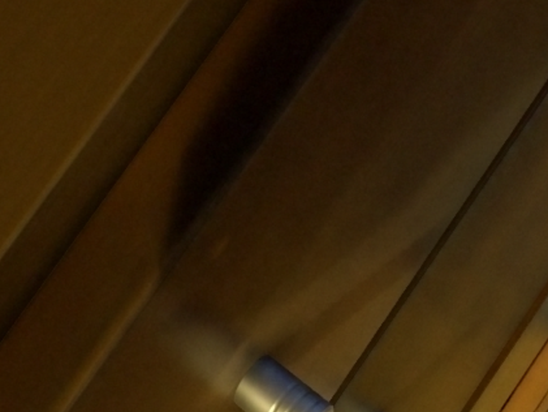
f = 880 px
Q: How far is the spot at [228, 93] from where the picture was taken, in m?
A: The spot at [228, 93] sits about 0.130m away.
Q: Estimate how far from the lens the spot at [404, 237] is. [m]
A: Maybe 0.213m.
Q: how far away is the spot at [240, 303] from the camera in this shot
[m]
A: About 0.153m from the camera.
Q: Depth to the spot at [180, 227], please. [m]
A: The spot at [180, 227] sits about 0.126m away.
Q: Guess how far the spot at [525, 407] is from the lens. [m]
A: I'd estimate 0.689m.
Q: For this image, determine the depth of the spot at [155, 314]. [m]
A: Maybe 0.130m.
Q: Say the depth of the spot at [234, 37]. [m]
A: 0.133m from the camera.
